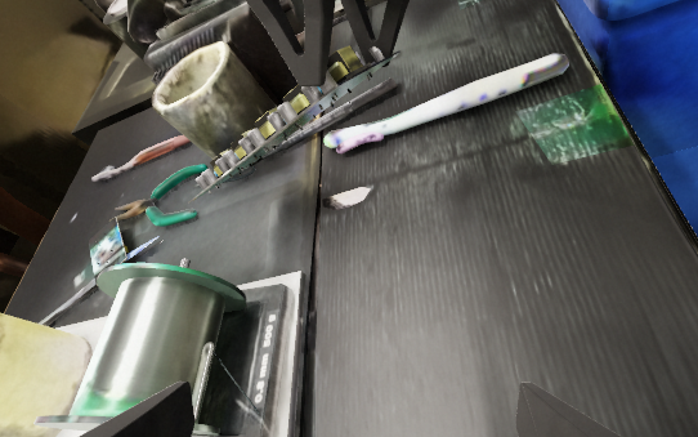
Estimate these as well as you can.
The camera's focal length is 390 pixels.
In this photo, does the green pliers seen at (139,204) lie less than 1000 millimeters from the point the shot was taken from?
yes
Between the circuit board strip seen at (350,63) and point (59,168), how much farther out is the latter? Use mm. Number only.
581
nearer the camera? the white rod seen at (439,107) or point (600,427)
point (600,427)
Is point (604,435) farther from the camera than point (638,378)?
no
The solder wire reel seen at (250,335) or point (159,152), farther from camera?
point (159,152)
